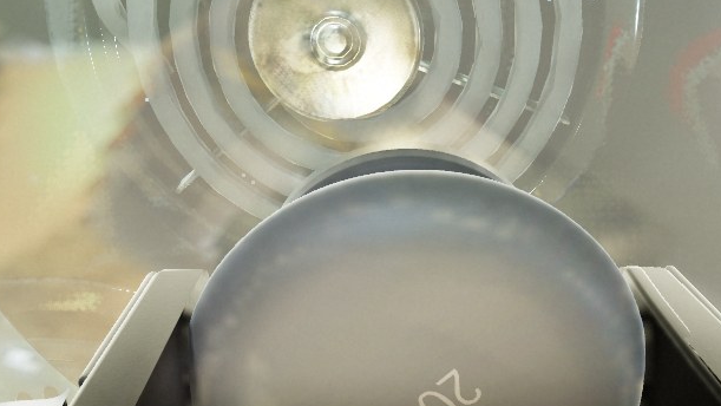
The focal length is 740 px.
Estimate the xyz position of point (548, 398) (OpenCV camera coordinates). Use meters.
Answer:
(0.020, 0.021, 0.080)

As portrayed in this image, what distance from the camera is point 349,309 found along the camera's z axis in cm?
7.5

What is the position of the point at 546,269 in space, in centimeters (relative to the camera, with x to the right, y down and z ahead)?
(1.9, 0.7, 7.4)

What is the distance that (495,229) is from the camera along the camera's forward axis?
7.3 centimetres

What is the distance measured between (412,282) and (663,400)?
0.030 m

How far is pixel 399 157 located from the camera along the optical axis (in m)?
0.096

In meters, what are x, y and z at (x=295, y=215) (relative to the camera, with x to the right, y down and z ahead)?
(-0.007, 0.001, 0.075)

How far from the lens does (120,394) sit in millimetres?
65

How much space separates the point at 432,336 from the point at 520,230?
0.047 ft

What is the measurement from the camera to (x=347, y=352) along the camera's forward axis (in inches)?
3.04

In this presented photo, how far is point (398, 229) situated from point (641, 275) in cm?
3.4

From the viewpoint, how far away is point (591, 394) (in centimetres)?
8.0

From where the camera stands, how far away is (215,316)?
0.078m

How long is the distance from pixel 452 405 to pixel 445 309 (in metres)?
0.012

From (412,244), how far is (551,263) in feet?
0.047

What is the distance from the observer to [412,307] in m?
0.075

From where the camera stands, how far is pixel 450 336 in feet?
0.250
